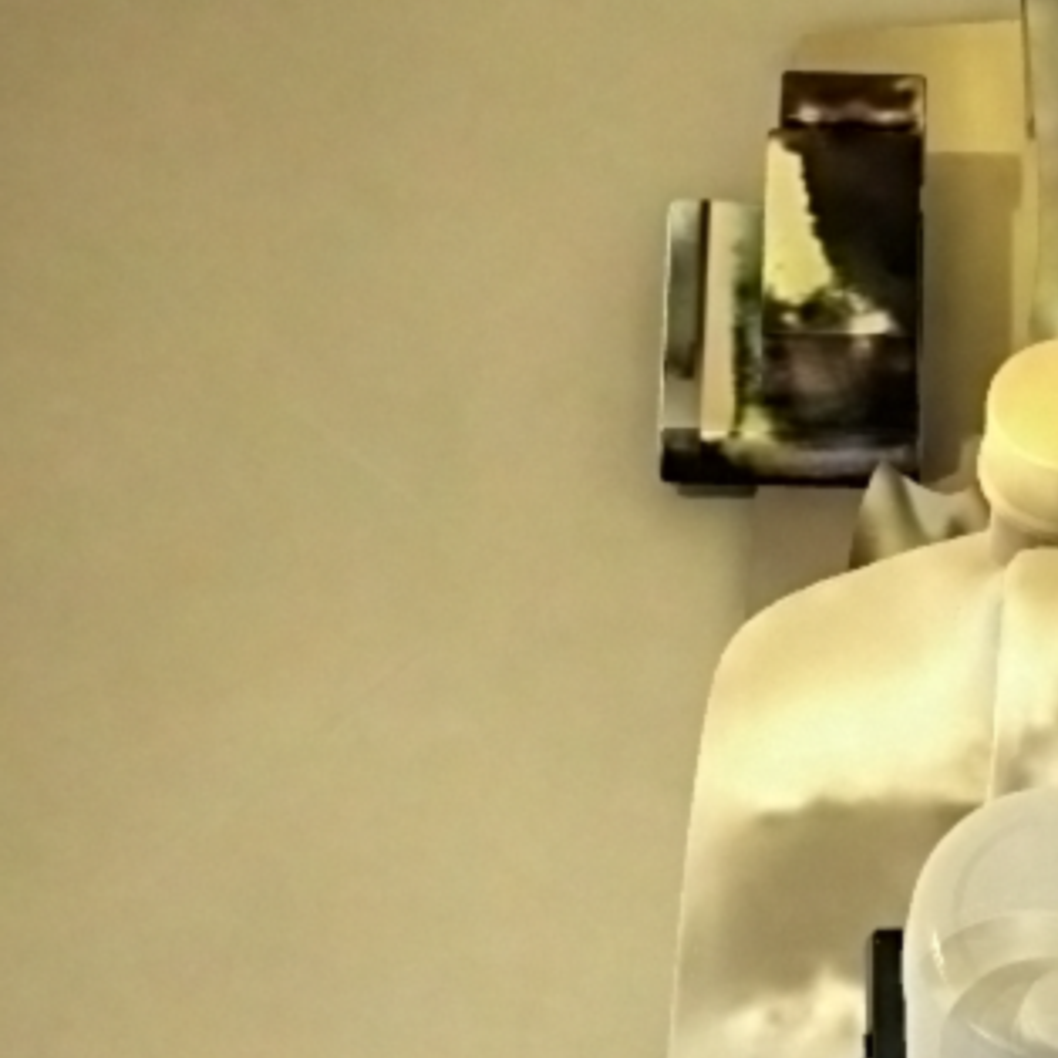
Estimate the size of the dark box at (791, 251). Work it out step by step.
Real size: about 11.3 cm
Edge pixels: (789, 485), (794, 71)
Size in pixels = sqrt((794 - 789)^2 + (485 - 71)^2) = 414 px
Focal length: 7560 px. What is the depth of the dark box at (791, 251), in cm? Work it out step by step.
Distance = focal length * real size / size in pixels = 7560 * 11.3 / 414 = 206.3 cm
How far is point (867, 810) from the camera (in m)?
1.659
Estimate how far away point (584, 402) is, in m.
2.001
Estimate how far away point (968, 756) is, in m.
1.664
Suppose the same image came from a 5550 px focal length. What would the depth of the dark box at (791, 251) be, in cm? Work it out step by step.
Distance = focal length * real size / size in pixels = 5550 * 11.3 / 414 = 151.5 cm
